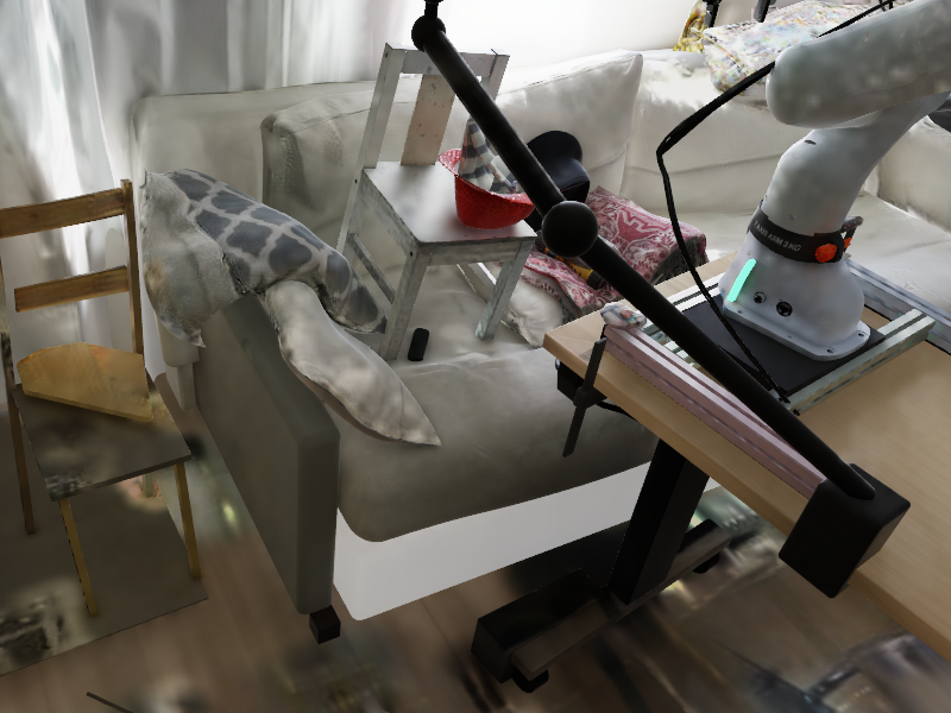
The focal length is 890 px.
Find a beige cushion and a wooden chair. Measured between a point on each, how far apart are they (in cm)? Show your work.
Beige cushion: pixel (335, 370), depth: about 141.9 cm
Wooden chair: pixel (82, 429), depth: about 172.3 cm
Offset across the image: about 52.1 cm
Depth offset = 172.3 - 141.9 = 30.4 cm
Distance = sqrt(offset across the image^2 + depth offset^2) = sqrt(52.1^2 + 30.4^2) = 60.3 cm
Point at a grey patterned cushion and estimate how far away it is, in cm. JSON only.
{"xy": [224, 246], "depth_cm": 155.0}
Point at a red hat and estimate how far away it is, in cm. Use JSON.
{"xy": [491, 214], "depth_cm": 164.3}
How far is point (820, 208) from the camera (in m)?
1.191
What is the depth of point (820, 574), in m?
1.054
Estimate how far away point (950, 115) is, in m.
2.870
